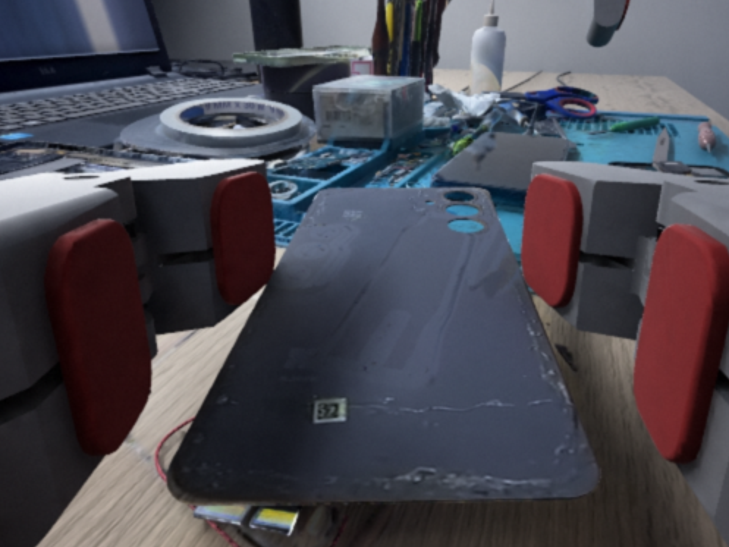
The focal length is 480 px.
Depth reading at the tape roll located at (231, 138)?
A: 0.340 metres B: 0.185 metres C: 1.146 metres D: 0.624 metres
A

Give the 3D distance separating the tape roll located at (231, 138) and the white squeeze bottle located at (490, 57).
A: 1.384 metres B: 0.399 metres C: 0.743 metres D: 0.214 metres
B

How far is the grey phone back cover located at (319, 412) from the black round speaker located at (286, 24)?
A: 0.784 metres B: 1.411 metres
A

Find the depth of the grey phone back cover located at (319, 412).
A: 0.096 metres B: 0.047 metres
A

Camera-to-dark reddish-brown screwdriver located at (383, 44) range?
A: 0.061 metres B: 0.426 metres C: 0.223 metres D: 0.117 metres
B

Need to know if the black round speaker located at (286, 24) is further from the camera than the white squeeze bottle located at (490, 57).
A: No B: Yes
B

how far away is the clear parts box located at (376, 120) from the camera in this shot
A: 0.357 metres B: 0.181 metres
A

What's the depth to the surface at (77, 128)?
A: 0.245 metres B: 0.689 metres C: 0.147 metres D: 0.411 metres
D

